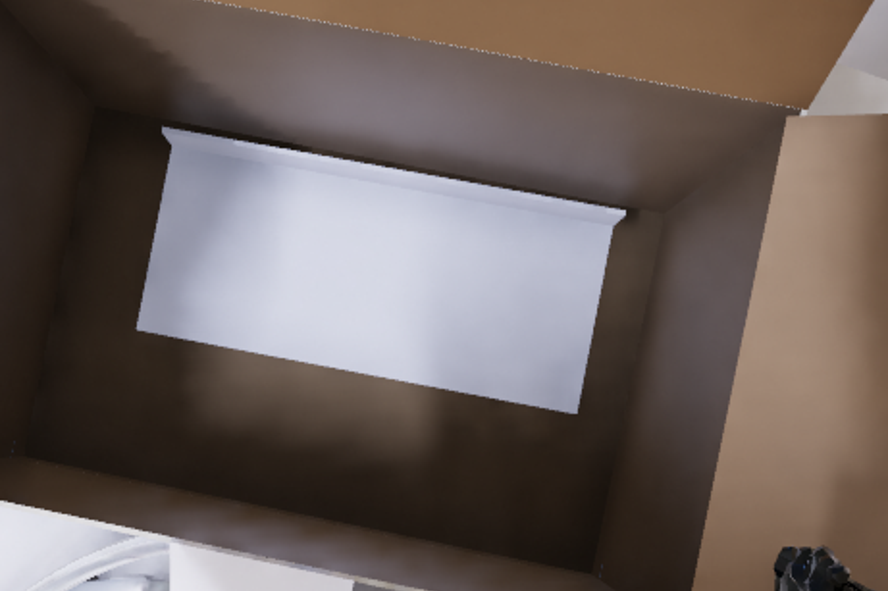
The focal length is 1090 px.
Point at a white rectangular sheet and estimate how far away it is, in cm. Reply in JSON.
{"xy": [326, 230], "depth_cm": 21.9}
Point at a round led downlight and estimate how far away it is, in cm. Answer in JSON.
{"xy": [122, 547], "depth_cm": 20.6}
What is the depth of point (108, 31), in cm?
17.3
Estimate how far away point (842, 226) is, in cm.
13.9
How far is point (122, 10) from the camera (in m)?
0.161
